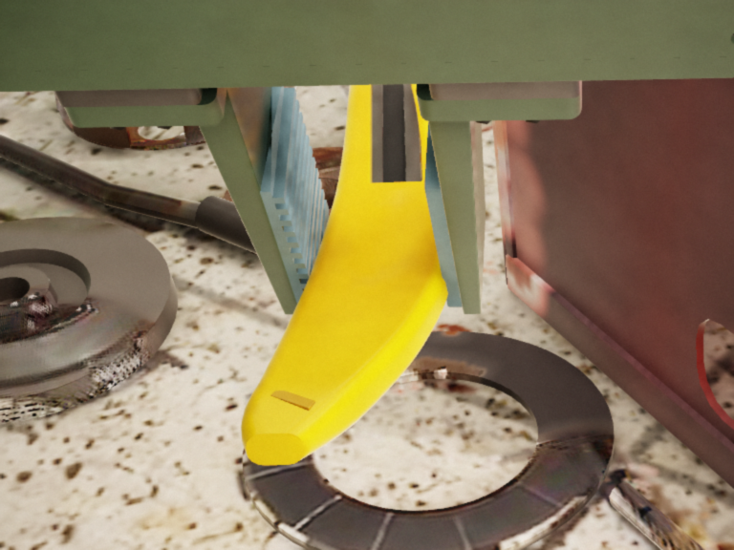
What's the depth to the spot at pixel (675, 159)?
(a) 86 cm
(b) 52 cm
(b)
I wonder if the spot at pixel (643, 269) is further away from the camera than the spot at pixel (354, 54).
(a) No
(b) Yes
(b)
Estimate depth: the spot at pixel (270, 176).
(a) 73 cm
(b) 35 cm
(b)
